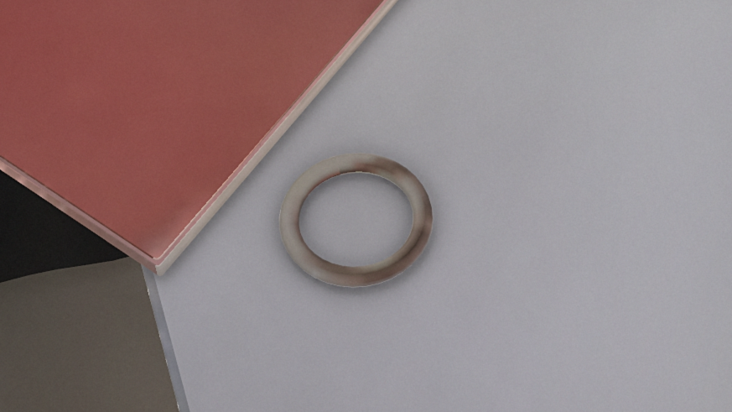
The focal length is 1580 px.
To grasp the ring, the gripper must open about 0.074 m.
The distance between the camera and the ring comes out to 0.752 m.
